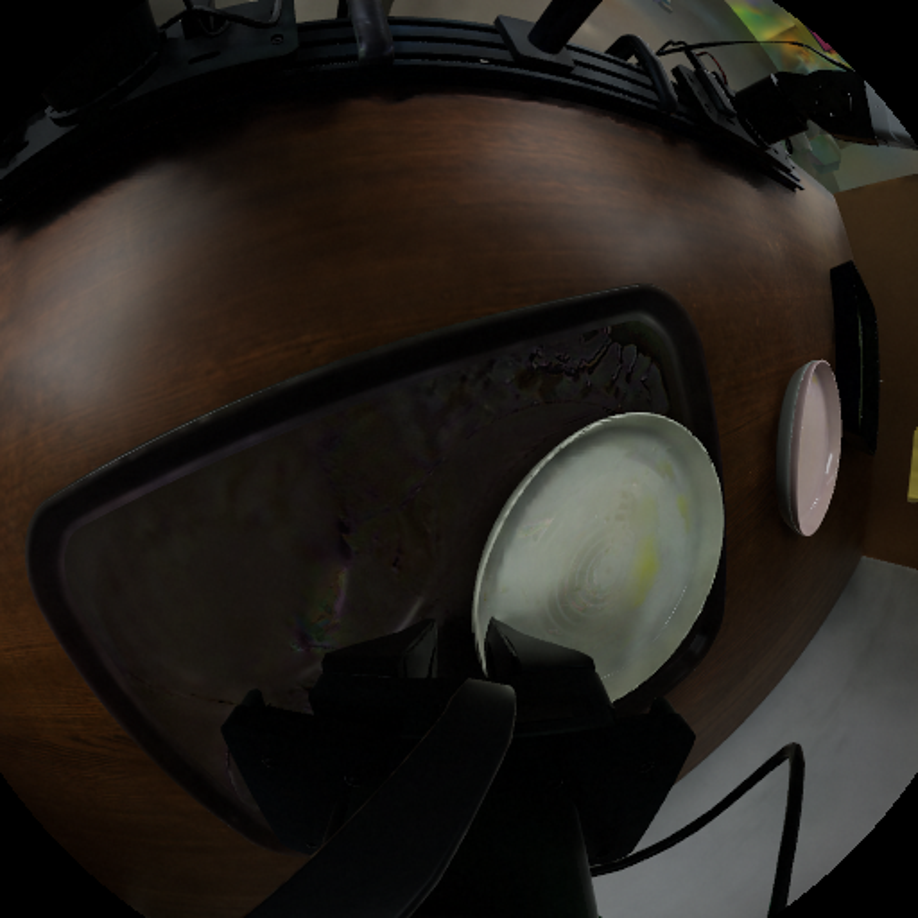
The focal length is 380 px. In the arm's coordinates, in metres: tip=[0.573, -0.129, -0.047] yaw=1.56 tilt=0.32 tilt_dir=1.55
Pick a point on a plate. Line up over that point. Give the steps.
Plate: at (784, 454)
Where the gripper would land: (446, 606)
Offset right in the image ≈ 0.306 m
Offset up in the image ≈ 0.067 m
Image right, in the arm's axes = (cos(yaw), sin(yaw)) = (cos(1.56), sin(1.56)) = (0.011, 1.000)
Image up, in the arm's axes = (-sin(yaw), cos(yaw)) = (-1.000, 0.011)
Move = offset right × image right + offset up × image up = 0.306 × (0.011, 1.000) + 0.067 × (-1.000, 0.011) = (-0.064, 0.307) m
Target = tip + move = (0.573, -0.129) + (-0.064, 0.307) = (0.509, 0.178) m
Distance to move = √((-0.064)² + 0.307²) = 0.314 m
Lined up before moving (within 0.02 m)? 0.314 ≥ 0.02, so no
